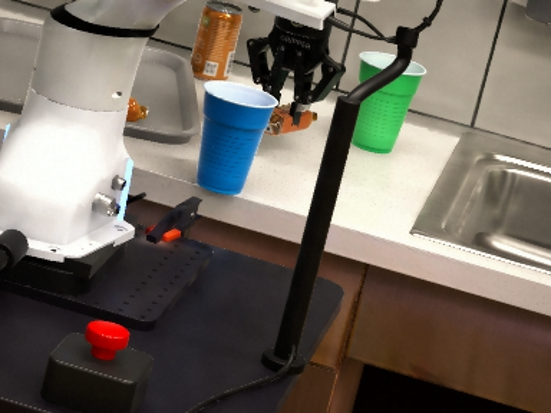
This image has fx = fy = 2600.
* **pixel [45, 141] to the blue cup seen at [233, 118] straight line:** 0.4 m.
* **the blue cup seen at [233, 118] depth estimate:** 3.1 m.
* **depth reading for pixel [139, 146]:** 3.2 m.
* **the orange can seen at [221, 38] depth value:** 3.6 m.
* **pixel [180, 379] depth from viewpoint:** 2.6 m.
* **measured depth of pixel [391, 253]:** 3.1 m.
